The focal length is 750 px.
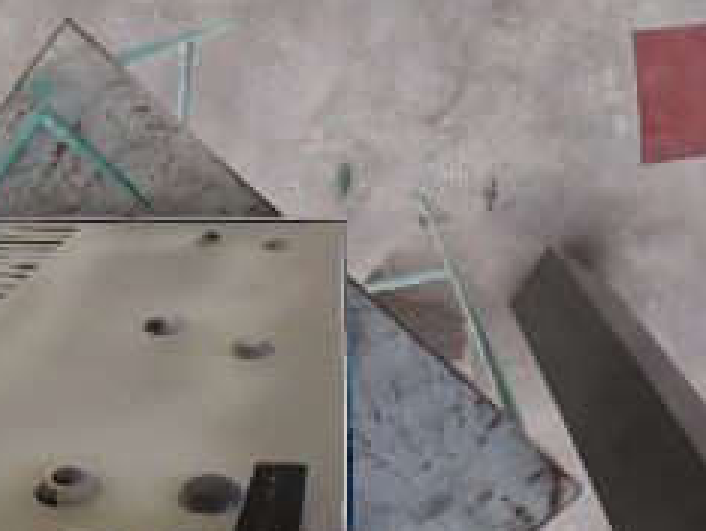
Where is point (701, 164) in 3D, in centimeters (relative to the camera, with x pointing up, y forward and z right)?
(16.5, 123.7, 62.8)

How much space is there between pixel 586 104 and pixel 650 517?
0.73 m

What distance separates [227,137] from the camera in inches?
47.95

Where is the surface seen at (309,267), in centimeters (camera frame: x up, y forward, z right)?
(-0.1, 33.9, -2.0)

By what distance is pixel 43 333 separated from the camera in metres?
0.27

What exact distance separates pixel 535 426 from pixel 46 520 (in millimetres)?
1362

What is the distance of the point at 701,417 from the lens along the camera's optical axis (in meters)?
0.82

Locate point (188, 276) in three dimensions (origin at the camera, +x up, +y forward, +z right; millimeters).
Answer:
(-5, 328, -73)

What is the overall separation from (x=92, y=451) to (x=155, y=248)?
0.601 ft

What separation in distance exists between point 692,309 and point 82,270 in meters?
1.28

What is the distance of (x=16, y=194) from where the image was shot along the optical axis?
0.43 m

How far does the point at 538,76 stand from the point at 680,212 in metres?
0.37

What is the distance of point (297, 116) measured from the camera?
1206 millimetres

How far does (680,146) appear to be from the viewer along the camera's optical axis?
4.017ft

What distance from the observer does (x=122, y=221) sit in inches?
15.88

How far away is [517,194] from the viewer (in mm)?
1254

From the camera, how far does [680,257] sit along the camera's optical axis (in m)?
1.30
